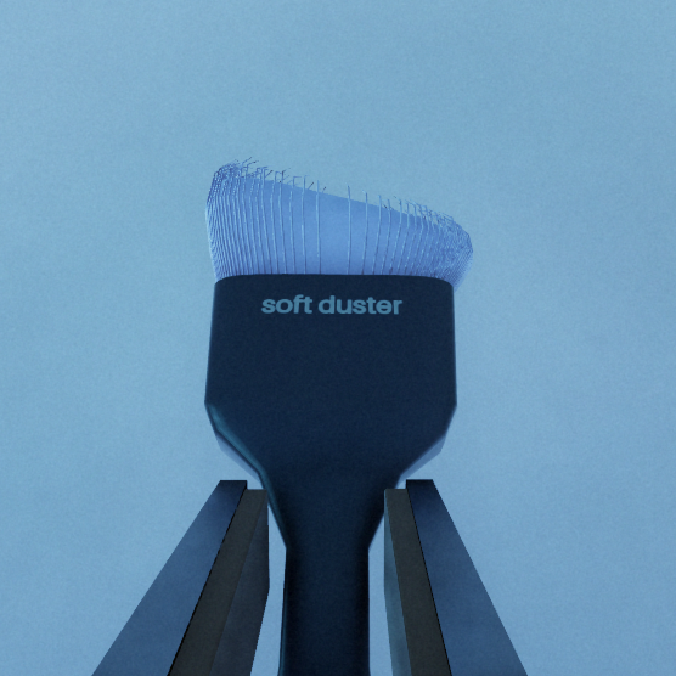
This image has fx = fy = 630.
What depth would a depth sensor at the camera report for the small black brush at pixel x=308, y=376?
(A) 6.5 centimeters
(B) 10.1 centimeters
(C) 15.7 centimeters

(B) 10.1 centimeters

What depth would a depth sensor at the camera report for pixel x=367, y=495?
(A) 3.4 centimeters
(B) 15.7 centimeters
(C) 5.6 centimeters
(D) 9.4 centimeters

(D) 9.4 centimeters

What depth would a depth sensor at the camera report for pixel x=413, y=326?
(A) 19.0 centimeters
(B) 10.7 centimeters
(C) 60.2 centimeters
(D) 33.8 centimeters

(B) 10.7 centimeters

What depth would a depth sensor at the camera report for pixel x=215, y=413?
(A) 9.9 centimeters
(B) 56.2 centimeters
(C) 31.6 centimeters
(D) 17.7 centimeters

(A) 9.9 centimeters

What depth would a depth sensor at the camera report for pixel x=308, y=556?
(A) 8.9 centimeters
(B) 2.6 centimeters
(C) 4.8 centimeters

(A) 8.9 centimeters

